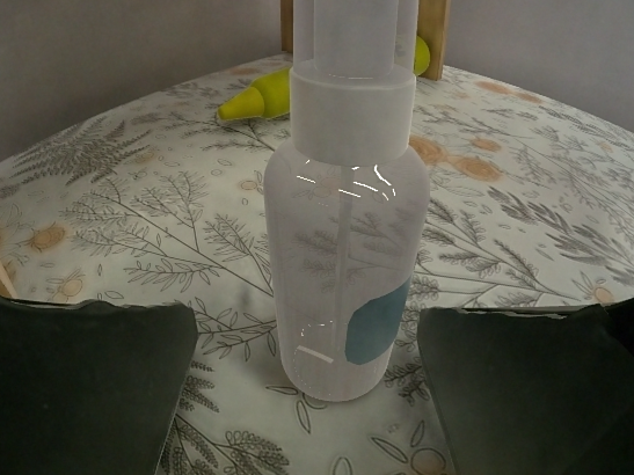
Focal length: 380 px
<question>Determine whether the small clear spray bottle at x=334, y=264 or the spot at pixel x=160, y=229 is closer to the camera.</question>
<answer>the small clear spray bottle at x=334, y=264</answer>
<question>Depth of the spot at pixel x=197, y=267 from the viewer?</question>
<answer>approximately 14.3 centimeters</answer>
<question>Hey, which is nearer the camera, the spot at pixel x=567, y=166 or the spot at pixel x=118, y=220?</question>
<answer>the spot at pixel x=118, y=220</answer>
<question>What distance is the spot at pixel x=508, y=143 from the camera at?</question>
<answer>approximately 23.8 centimeters</answer>
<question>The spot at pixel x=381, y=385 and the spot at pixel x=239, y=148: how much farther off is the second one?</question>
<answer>approximately 11.5 centimeters</answer>
